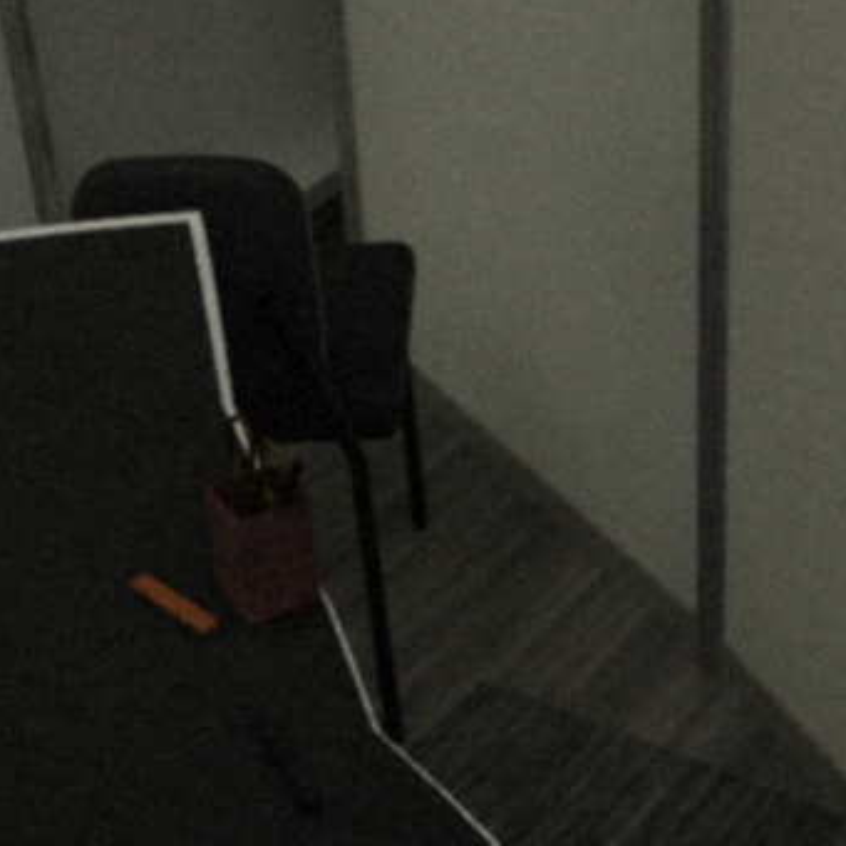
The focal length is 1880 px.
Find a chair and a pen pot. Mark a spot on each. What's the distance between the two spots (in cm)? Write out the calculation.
Chair: at (306, 368), depth ≈ 209.8 cm
Pen pot: at (276, 579), depth ≈ 126.8 cm
Gap in the image plane ≈ 17.8 cm
Depth gap = 209.8 − 126.8 = 83.0 cm
Straight-line distance = √(gap in the image plane² + depth gap²) = √(17.8² + 83.0²) = 84.9 cm
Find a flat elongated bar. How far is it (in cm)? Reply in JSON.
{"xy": [192, 614], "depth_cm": 128.3}
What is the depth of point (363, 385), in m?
2.16
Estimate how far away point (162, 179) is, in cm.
205.3
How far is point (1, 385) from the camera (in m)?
1.64
